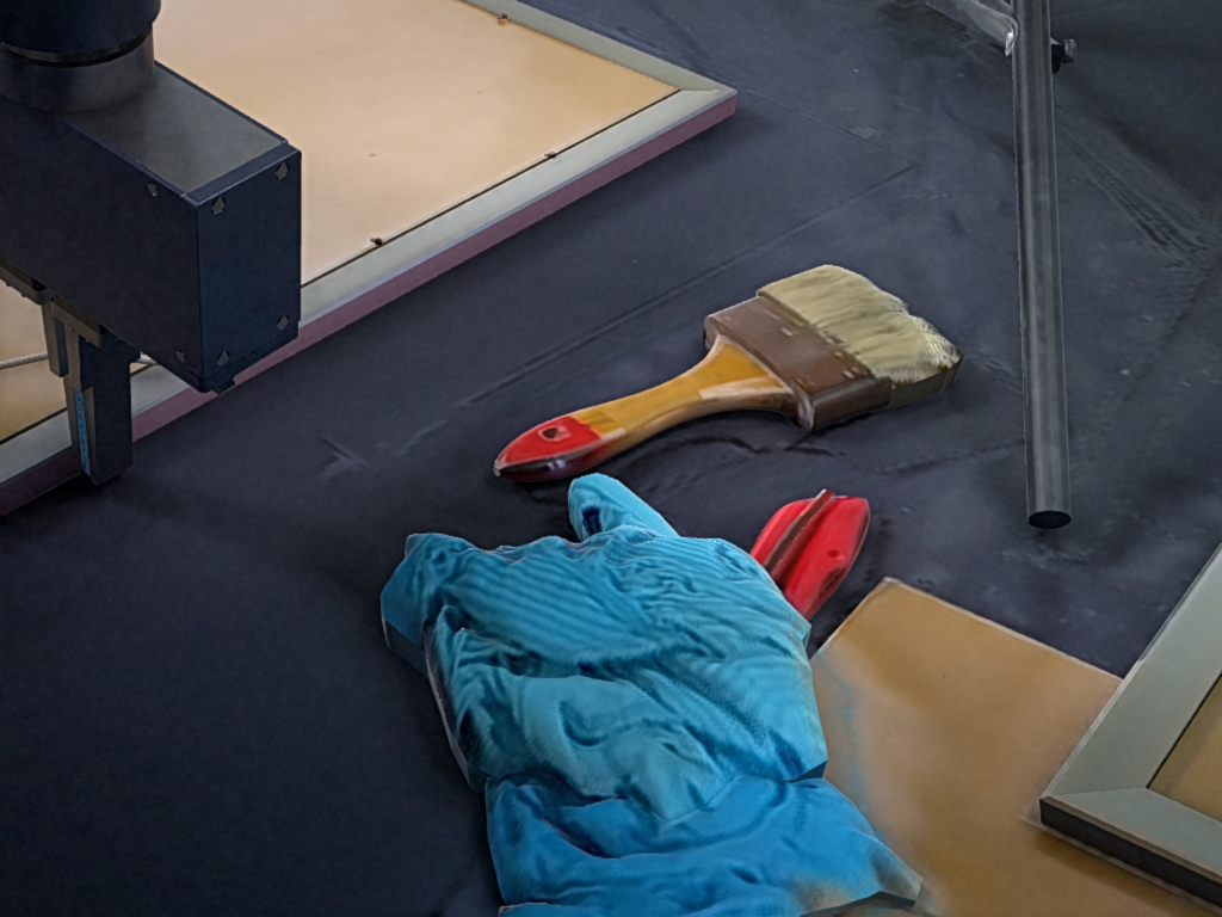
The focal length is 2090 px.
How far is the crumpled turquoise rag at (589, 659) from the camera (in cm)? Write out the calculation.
Physical size ≈ 11.9 cm
Opposite edges: (438, 704), (787, 602)
Apparent size = √((787 − 438)² + (704 − 602)²) = 364 px
Depth = focal length × physical size / apparent size = 2090 × 11.9 / 364 = 68.3 cm
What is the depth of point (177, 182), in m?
0.612
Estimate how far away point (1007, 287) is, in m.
0.920
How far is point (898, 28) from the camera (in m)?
1.136
